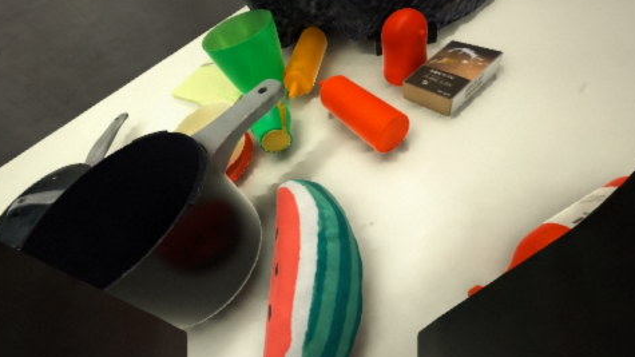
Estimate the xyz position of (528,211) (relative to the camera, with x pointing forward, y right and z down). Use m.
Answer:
(0.155, 0.136, 0.022)

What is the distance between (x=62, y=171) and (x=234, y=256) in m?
0.264

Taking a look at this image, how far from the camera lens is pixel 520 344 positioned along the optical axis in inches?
1.50

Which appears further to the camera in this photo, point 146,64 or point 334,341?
point 146,64

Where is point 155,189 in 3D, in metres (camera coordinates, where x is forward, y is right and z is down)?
(0.206, -0.132, 0.009)

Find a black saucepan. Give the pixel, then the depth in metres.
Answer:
(178, 268), 0.123 metres

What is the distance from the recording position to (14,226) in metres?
0.251

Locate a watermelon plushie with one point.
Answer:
[300,317]

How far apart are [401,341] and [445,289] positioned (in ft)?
0.130

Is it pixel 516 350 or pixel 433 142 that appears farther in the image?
pixel 433 142

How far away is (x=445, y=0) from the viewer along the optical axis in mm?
266

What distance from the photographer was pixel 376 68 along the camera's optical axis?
0.286m

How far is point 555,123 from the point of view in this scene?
0.607 feet

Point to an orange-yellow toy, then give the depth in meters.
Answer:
(317, 42), 0.299 meters

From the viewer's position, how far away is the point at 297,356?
111 millimetres

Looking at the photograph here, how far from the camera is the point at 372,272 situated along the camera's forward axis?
0.528 feet

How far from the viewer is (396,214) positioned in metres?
0.179

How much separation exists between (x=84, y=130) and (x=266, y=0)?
1.180 feet

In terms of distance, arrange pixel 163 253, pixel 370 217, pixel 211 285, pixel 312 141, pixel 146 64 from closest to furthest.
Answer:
pixel 163 253 < pixel 211 285 < pixel 370 217 < pixel 312 141 < pixel 146 64

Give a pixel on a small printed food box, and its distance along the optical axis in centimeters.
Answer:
(443, 95), 20.6 centimeters

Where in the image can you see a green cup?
[258, 60]

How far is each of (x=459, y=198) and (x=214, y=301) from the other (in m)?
0.177
